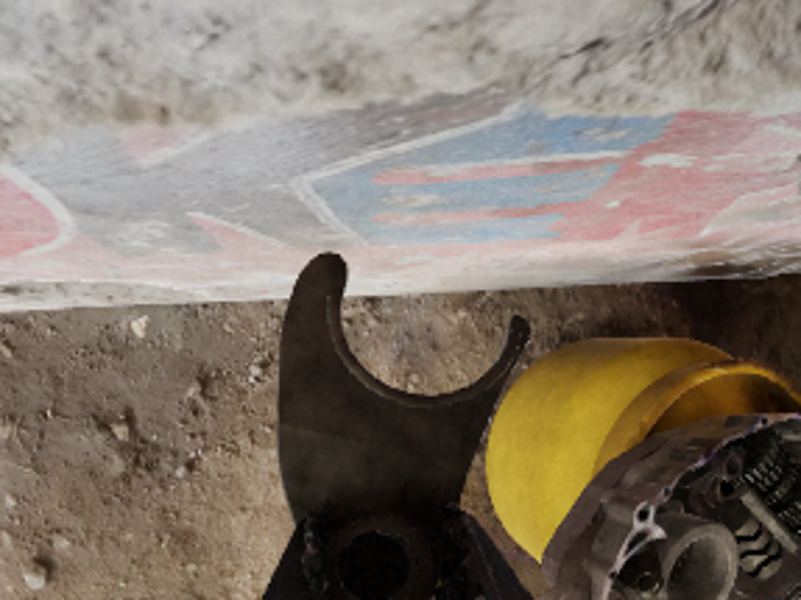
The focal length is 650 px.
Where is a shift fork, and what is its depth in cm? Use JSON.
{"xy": [367, 428], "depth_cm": 9.9}
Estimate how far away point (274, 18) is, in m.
0.134
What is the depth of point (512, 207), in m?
0.294
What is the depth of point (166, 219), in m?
0.275
